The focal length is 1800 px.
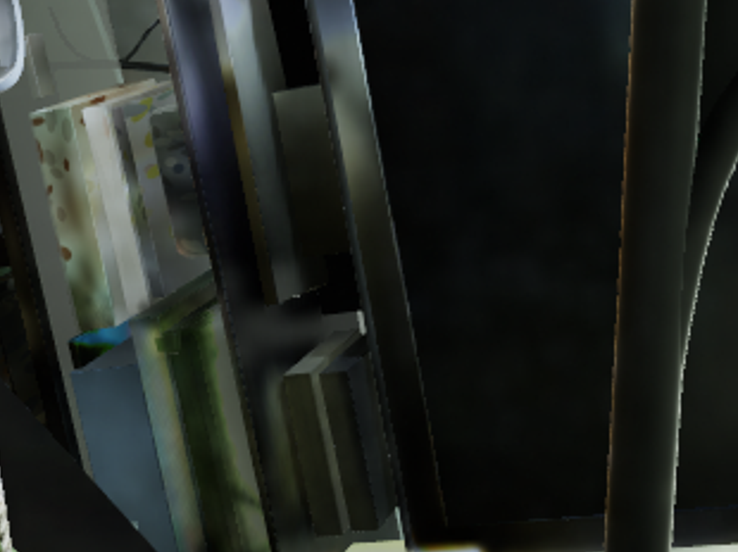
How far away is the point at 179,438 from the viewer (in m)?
2.129

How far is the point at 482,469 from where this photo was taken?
2.131 meters

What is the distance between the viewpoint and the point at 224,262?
79.14 inches

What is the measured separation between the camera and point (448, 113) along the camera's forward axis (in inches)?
81.93

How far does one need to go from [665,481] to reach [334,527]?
1999 millimetres

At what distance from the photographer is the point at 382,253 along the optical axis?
2.123 metres

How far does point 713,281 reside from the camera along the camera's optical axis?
201.4cm

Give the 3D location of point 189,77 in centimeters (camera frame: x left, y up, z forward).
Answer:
(19.8, 21.9, 197.8)

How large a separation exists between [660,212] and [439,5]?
6.362 feet

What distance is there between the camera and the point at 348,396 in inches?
82.50

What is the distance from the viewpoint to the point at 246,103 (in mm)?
2082

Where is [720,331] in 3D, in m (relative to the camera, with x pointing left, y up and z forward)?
(-0.392, -0.063, 2.020)

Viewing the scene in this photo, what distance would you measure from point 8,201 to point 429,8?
1.780 feet

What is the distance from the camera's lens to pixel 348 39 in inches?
82.59

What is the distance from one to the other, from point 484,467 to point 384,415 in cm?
13.4

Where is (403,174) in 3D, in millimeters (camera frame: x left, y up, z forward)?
(-40, 118, 2109)

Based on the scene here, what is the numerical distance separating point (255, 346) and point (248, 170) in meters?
0.204
